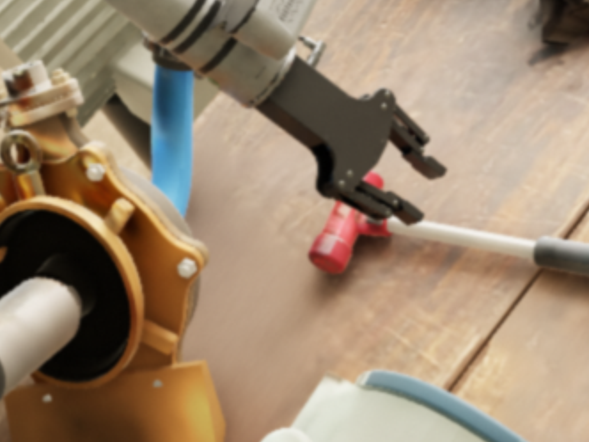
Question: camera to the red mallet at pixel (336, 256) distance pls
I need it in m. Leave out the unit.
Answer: 1.34

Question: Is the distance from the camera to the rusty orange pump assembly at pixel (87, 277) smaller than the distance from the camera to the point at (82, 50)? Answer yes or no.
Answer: yes

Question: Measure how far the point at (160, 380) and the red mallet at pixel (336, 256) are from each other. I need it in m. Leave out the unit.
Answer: 0.16

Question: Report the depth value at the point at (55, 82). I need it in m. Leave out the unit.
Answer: 1.29

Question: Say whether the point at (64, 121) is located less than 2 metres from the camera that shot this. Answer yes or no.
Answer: yes

